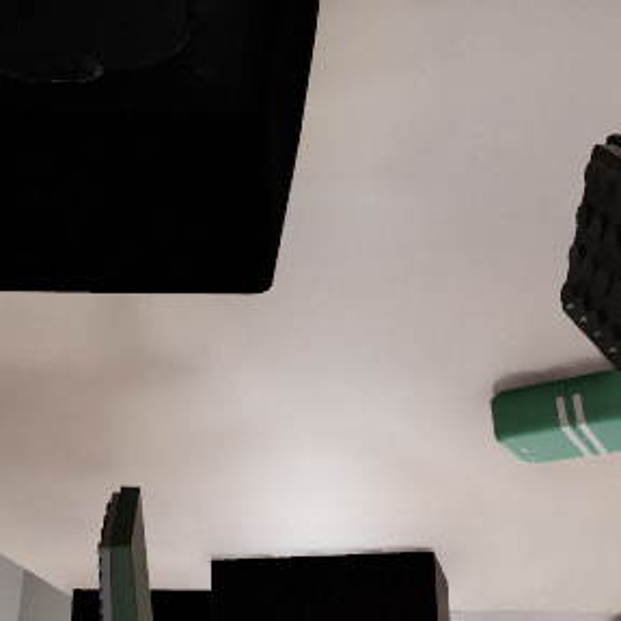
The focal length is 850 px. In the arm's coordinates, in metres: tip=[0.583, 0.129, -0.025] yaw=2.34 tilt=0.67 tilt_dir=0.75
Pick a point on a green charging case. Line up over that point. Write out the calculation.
Green charging case: pixel (594, 402)
Going straight down, the gripper lands: above the image
Offset right in the image: about 0.142 m
Offset up in the image: about -0.196 m
Image right, in the arm's axes = (cos(yaw), sin(yaw)) = (cos(2.34), sin(2.34)) = (-0.696, 0.718)
Image up, in the arm's axes = (-sin(yaw), cos(yaw)) = (-0.718, -0.696)
Move = offset right * image right + offset up * image up = 0.142 * (-0.696, 0.718) + (-0.196) * (-0.718, -0.696) = (0.042, 0.238) m
New position = tip + move = (0.583, 0.129) + (0.042, 0.238) = (0.625, 0.367) m
Distance to move = sqrt(0.042^2 + 0.238^2) = 0.242 m
Lined up before moving (within 0.02 m)? 0.242 >= 0.02, so no
